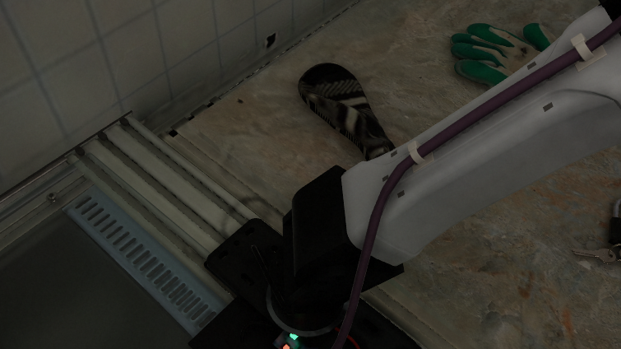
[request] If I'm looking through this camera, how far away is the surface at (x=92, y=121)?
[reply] 25.6 inches
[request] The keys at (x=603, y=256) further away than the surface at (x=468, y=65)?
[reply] Nope
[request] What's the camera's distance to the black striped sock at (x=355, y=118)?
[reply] 25.7 inches
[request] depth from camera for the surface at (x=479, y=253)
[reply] 22.8 inches
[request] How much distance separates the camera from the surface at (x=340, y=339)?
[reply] 15.5 inches
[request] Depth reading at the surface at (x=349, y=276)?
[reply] 16.0 inches
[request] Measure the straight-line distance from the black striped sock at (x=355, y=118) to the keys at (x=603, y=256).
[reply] 11.1 inches
